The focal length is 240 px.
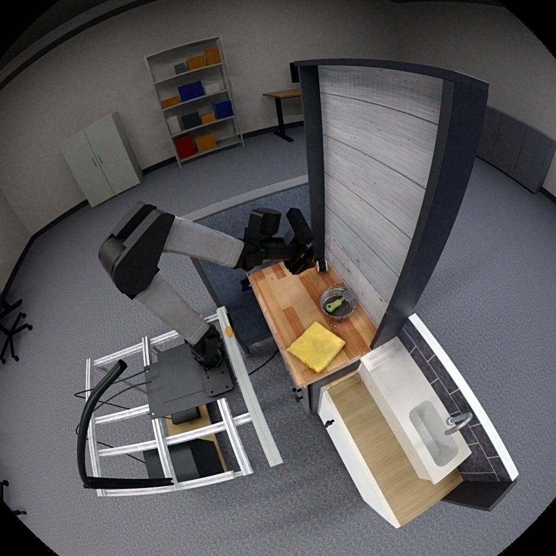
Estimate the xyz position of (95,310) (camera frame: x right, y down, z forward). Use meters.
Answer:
(-1.467, 0.264, 1.564)

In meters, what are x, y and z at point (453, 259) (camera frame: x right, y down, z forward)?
(1.263, -0.131, 1.435)

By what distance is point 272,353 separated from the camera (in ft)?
3.978

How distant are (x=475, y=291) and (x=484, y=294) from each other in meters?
0.074

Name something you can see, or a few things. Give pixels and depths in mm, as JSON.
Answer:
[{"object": "yellow towel", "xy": [306, 346], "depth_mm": 578}]

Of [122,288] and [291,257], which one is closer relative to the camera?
[122,288]

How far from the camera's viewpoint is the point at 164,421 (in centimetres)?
101.2

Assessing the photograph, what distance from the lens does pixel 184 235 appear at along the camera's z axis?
35.1 centimetres

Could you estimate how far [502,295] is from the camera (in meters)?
1.175

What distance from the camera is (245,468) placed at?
417 mm

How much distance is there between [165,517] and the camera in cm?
66.4

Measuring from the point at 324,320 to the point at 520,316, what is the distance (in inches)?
62.00

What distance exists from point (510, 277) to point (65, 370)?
3401 millimetres

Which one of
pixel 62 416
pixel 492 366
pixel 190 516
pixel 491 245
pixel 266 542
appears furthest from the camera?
pixel 491 245

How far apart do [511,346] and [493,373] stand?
0.256 meters

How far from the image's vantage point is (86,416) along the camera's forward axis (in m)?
0.184

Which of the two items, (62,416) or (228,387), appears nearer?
(228,387)

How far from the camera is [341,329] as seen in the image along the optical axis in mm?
604
